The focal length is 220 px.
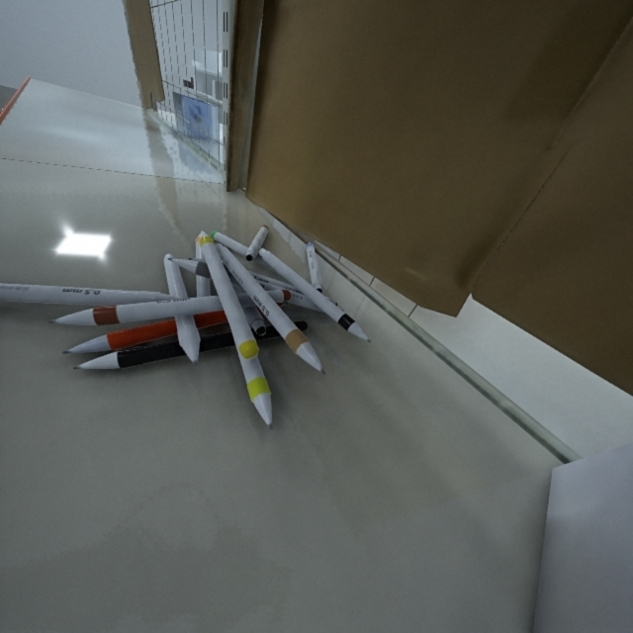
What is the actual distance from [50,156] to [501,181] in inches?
20.59

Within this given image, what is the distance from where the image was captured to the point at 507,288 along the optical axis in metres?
0.147

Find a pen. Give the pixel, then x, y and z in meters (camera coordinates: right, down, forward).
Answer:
[141, 331], at (-0.103, 0.009, 0.131)

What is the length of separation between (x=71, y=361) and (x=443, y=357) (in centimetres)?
25.9

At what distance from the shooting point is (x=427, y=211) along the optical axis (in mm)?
170

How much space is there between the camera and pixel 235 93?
0.966 ft

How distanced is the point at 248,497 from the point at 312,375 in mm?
72

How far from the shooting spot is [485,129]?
0.136m

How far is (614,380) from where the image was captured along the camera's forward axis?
0.400ft

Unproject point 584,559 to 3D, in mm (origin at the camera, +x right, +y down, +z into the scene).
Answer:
(112, 102, 93)

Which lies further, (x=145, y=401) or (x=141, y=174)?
(x=141, y=174)

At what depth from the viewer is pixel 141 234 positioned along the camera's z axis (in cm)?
22.1

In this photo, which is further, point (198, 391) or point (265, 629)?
point (198, 391)

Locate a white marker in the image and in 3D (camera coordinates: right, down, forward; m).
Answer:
(123, 313), at (-0.102, -0.002, 0.117)

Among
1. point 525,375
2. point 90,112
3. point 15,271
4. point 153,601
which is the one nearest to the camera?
point 153,601

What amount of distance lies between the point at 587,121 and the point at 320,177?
0.649 feet

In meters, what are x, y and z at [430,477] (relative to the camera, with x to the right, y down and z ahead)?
(0.063, 0.088, 0.121)

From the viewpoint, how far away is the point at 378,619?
0.263 ft

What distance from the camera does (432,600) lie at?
87mm
